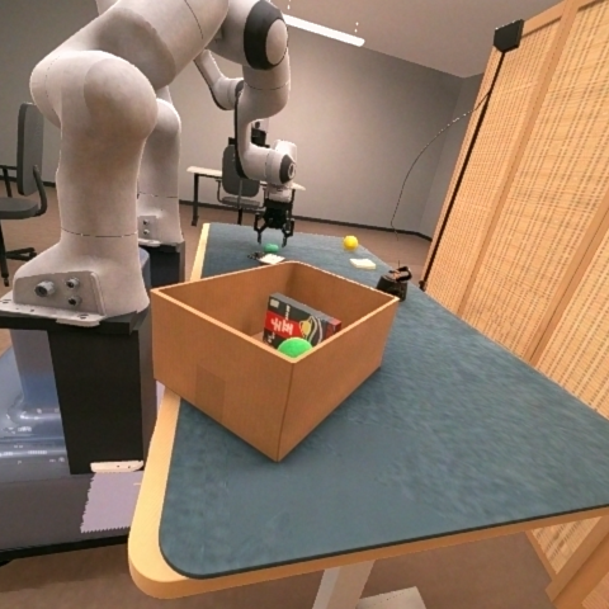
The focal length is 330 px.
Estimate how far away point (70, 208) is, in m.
0.50
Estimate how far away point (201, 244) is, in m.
1.16
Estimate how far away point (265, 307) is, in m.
0.62
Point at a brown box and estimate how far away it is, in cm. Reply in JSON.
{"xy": [220, 349], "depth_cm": 37.0}
